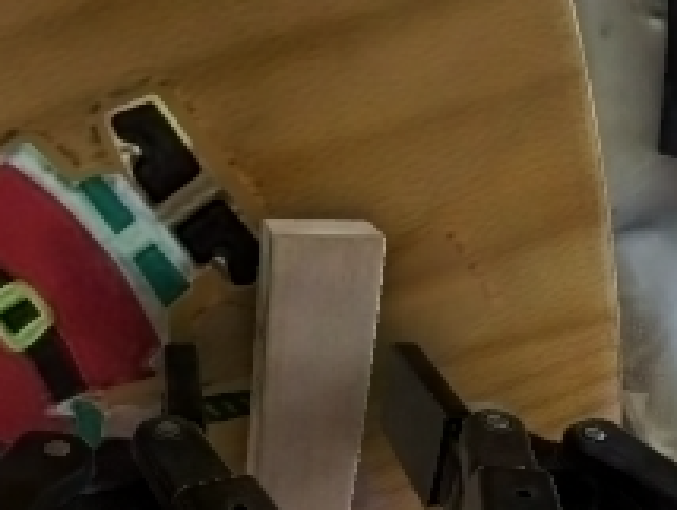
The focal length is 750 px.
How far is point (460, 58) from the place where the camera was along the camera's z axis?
16.6 cm

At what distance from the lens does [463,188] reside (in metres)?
0.175

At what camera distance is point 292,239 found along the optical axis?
0.153 meters

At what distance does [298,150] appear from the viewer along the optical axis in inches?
6.42

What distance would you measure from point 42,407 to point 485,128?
12.4 cm

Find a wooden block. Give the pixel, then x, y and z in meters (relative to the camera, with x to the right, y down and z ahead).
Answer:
[311,315], at (-0.006, 0.013, 0.159)

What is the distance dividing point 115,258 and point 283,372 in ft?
0.147

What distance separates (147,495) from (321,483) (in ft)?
0.216

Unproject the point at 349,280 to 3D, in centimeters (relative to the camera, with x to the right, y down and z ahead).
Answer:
(0.2, 0.5, 15.9)

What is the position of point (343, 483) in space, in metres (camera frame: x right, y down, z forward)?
(0.002, 0.054, 0.174)

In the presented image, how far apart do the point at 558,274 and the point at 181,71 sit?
0.344ft

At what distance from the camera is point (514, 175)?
0.177m

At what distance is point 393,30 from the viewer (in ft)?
0.526

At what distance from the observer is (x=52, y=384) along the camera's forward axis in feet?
0.541

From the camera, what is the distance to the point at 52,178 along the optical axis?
15.2cm
